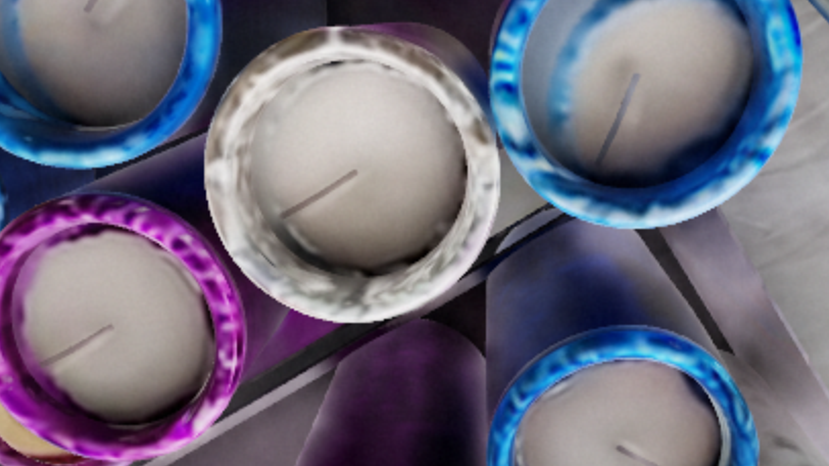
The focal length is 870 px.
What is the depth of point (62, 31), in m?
0.155
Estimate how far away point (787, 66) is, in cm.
14.2
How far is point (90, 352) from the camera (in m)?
0.165
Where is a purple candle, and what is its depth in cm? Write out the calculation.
Position in the image: (121, 332)
Edges: (67, 194), (185, 445)
Size in pixels = sqrt((185 - 67)^2 + (445 - 194)^2) = 277 px
True size: about 5.0 cm
Depth = focal length * true size / size in pixels = 870 * 5.0 / 277 = 15.7 cm
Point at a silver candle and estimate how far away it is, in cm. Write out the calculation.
Position in the image: (342, 180)
Edges: (342, 26), (362, 322)
Size in pixels = sqrt((362 - 342)^2 + (322 - 26)^2) = 297 px
True size: about 5.1 cm
Depth = focal length * true size / size in pixels = 870 * 5.1 / 297 = 14.9 cm
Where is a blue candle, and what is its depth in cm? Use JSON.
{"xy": [582, 325], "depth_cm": 16.4}
